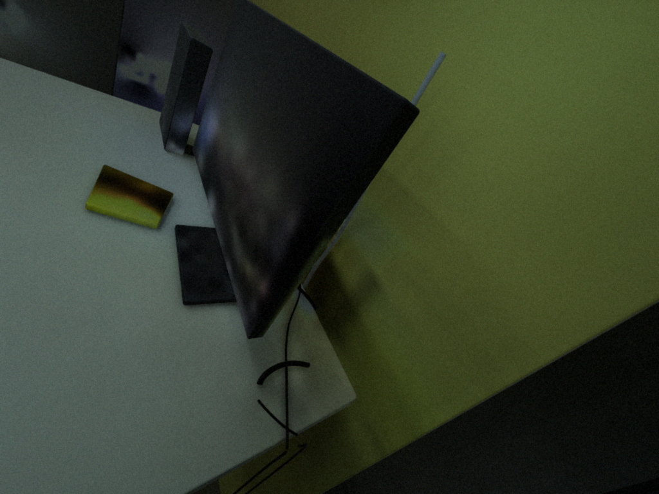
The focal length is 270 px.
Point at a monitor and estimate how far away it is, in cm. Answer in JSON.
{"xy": [304, 164], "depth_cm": 29.4}
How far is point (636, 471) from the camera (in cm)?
45.9
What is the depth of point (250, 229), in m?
0.38
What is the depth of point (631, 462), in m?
0.46
